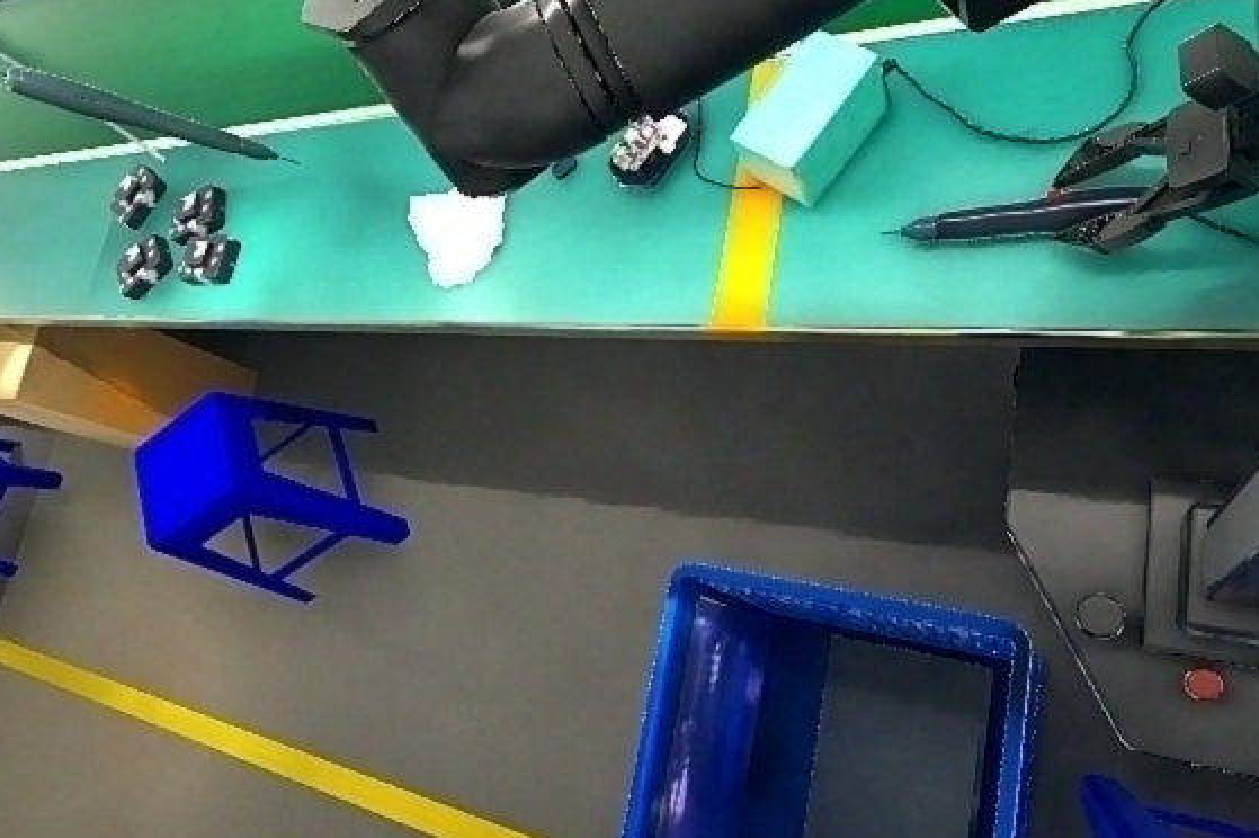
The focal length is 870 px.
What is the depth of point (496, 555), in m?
1.917
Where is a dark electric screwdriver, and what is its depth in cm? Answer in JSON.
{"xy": [994, 219], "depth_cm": 88.3}
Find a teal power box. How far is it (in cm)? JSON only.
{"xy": [820, 79], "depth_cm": 95.1}
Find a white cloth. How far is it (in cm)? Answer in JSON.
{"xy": [447, 230], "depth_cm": 125.9}
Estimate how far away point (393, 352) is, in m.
2.236
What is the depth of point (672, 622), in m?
1.113
